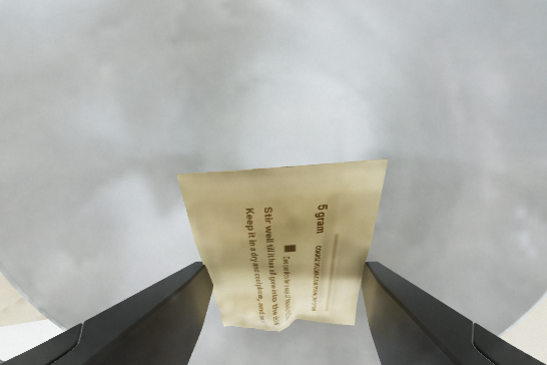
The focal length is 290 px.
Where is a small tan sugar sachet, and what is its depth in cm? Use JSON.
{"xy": [238, 223], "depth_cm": 7.3}
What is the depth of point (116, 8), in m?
0.071
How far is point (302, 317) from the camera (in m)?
0.109
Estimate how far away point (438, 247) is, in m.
0.135
